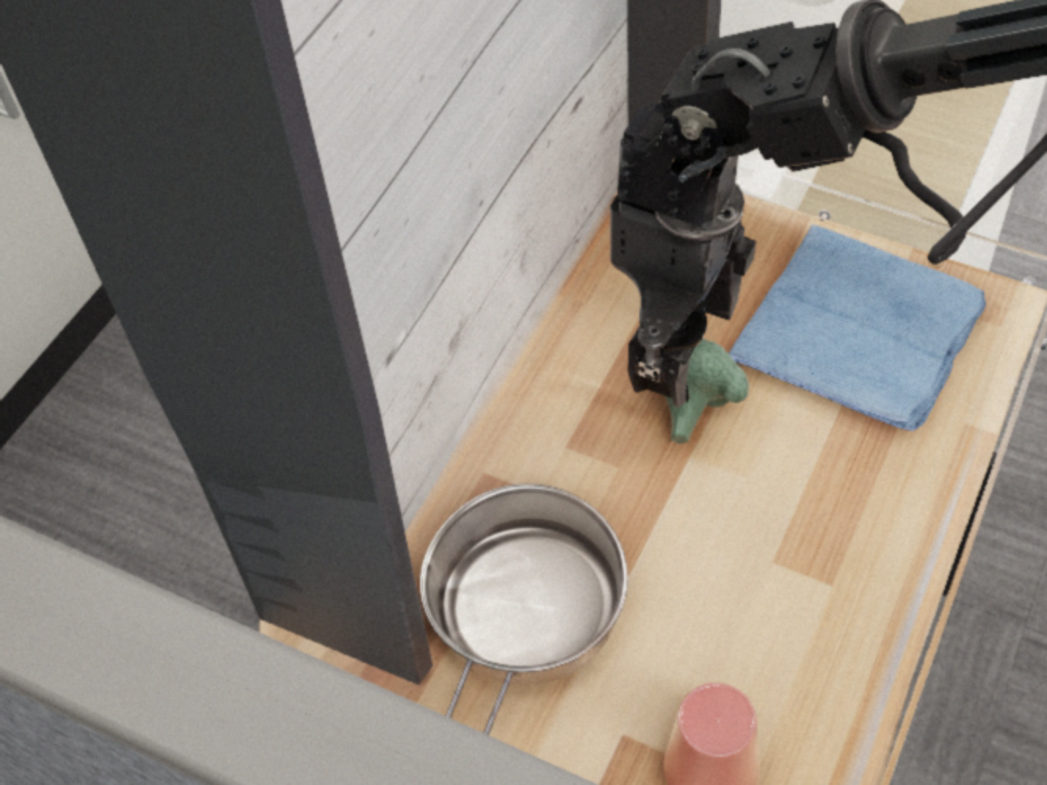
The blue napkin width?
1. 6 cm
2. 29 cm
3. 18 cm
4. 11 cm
4. 11 cm
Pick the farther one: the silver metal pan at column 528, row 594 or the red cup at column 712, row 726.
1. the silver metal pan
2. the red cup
1. the silver metal pan
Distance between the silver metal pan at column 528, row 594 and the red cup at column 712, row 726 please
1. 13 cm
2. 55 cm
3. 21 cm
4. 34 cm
1. 13 cm
